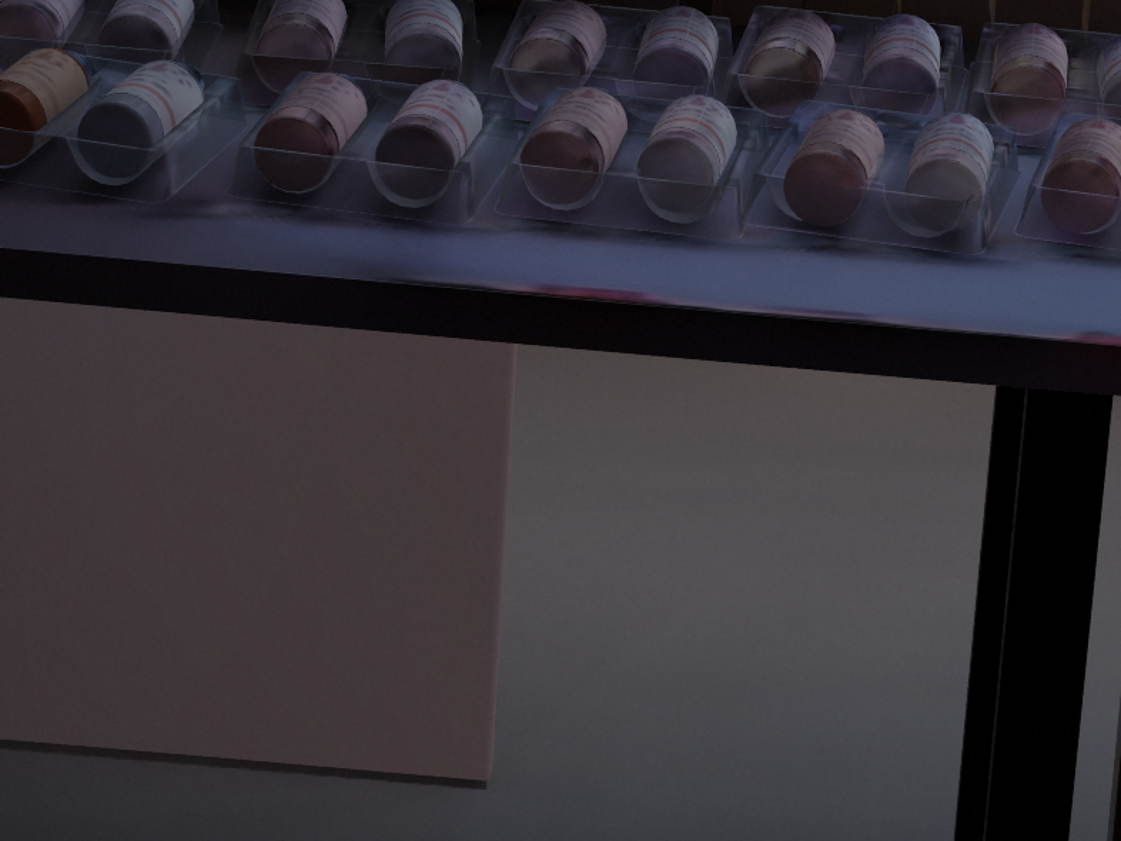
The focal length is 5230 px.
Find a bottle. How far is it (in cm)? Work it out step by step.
Location: (422, 39)
Endpoints: (386, 24), (462, 34)
Apparent size = √((462 - 386)² + (34 - 24)²) = 77 px
True size ≈ 2.8 cm
Distance = focal length · true size / apparent size = 5230 · 2.8 / 77 = 190.2 cm
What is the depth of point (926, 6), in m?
2.02
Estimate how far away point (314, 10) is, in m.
1.91
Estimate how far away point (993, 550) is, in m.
2.33
